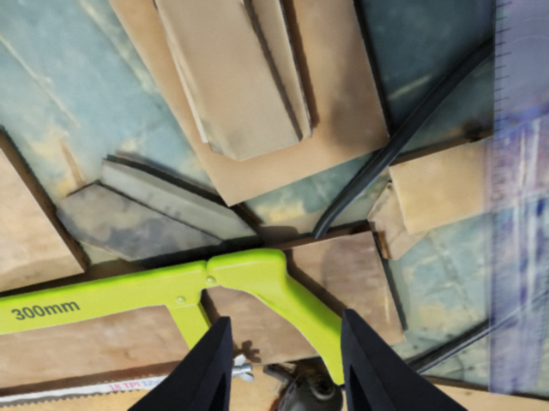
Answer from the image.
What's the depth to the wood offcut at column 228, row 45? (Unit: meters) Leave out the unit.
0.154
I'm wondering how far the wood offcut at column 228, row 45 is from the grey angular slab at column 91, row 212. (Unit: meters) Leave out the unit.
0.131
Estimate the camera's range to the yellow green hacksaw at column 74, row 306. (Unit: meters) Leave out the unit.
0.242
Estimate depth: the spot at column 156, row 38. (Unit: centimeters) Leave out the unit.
17.2
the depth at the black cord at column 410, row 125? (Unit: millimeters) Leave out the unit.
183
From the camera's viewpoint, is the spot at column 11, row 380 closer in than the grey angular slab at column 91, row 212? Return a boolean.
false
